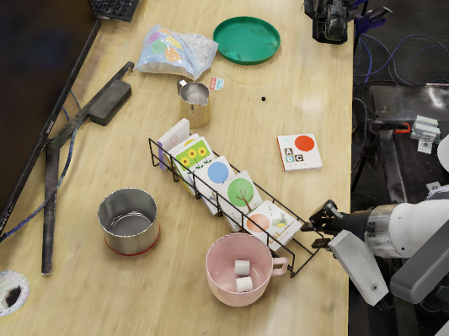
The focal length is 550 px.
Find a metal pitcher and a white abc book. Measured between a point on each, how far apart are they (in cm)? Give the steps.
Metal pitcher: pixel (199, 91), depth ≈ 132.4 cm
White abc book: pixel (302, 151), depth ≈ 129.6 cm
Offset in the image plane ≈ 28.4 cm
Depth offset = 132.4 - 129.6 = 2.8 cm
Straight-line distance = √(offset in the image plane² + depth offset²) = √(28.4² + 2.8²) = 28.5 cm
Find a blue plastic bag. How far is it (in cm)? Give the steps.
Position in the image: (191, 53)
Opposite edges: (141, 46), (211, 63)
Span in pixels = √((211 - 141)² + (63 - 46)²) = 72 px
Real span ≈ 18.1 cm
Distance = focal length × real span / span in pixels = 550 × 18.1 / 72 = 138.3 cm
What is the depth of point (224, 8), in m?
1.600
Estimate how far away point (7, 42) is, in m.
1.045
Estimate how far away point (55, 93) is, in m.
1.211
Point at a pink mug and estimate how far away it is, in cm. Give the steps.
Position in the image: (260, 258)
Opposite edges: (213, 293), (264, 243)
Span in pixels = √((264 - 213)² + (293 - 243)²) = 71 px
Real span ≈ 13.3 cm
Distance = focal length × real span / span in pixels = 550 × 13.3 / 71 = 103.0 cm
